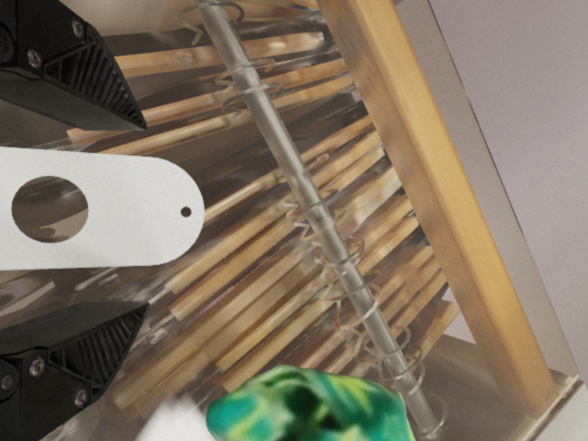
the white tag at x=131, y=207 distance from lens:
8 inches
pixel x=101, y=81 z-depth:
6 inches
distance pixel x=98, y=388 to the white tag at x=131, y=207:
3 inches
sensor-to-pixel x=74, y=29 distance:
5 inches
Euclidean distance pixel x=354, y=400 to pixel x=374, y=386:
1 inch
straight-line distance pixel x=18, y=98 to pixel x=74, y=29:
1 inch
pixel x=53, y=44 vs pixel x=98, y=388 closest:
pixel x=53, y=44
